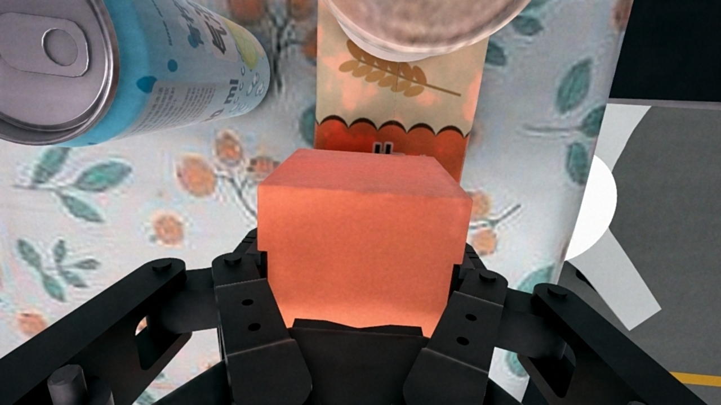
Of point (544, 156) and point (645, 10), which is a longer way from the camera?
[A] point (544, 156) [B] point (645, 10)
[B]
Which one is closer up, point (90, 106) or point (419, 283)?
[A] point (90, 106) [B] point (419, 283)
[A]
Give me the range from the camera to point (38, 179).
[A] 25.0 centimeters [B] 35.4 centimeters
[A]
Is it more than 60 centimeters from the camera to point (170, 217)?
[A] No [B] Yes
[A]
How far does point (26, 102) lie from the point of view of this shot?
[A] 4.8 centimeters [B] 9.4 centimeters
[B]
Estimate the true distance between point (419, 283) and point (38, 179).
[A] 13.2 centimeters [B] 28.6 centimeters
[B]
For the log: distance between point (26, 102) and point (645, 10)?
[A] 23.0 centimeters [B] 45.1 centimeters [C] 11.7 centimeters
[B]
